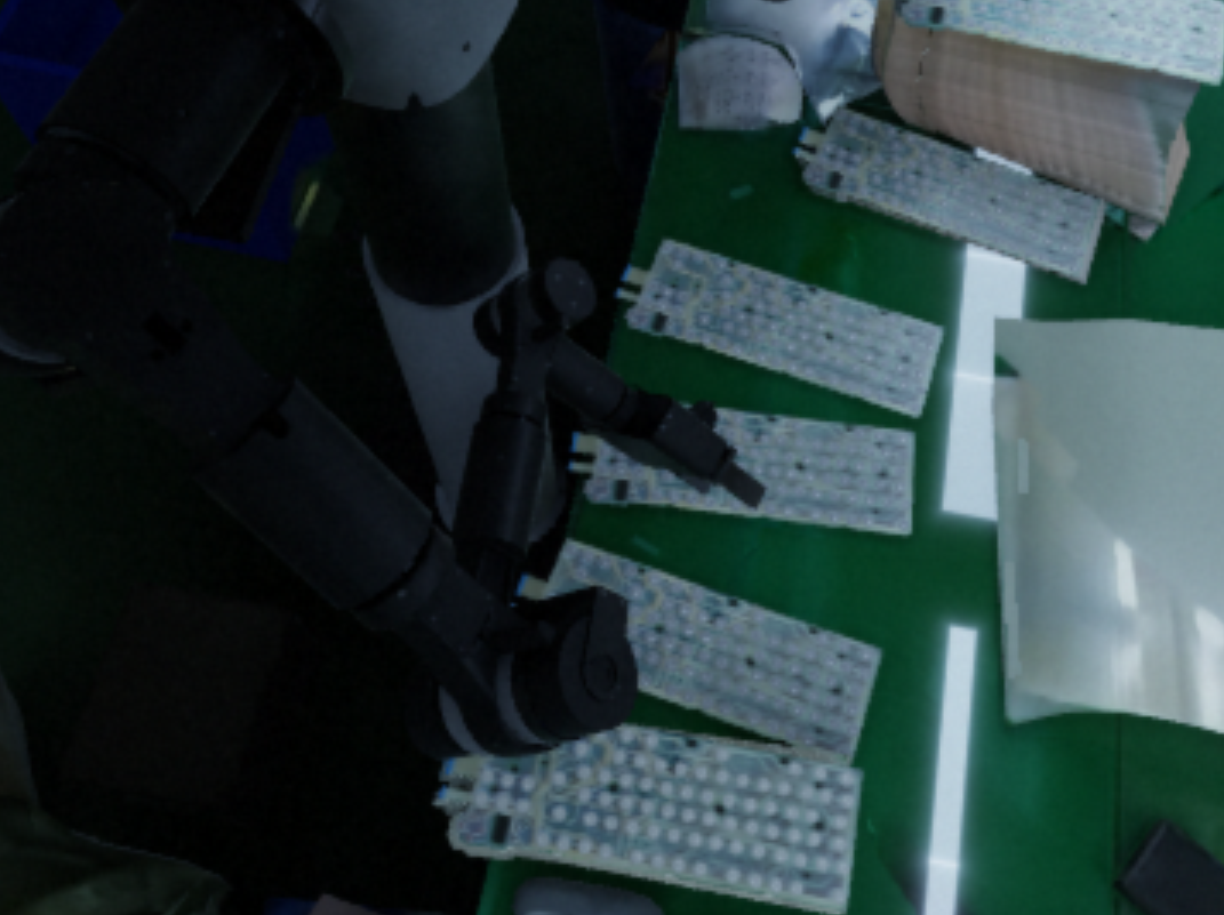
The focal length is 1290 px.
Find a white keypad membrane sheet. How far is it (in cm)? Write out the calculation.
Pixel: (711, 296)
Opposite edges: (624, 275), (932, 372)
Apparent size = √((932 - 624)² + (372 - 275)²) = 323 px
Actual size ≈ 37.4 cm
Depth = focal length × actual size / apparent size = 1290 × 37.4 / 323 = 149.4 cm
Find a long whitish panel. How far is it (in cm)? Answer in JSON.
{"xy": [1188, 22], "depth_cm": 143.0}
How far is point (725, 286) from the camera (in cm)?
151.5
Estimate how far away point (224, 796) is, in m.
1.734
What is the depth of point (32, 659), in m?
1.996
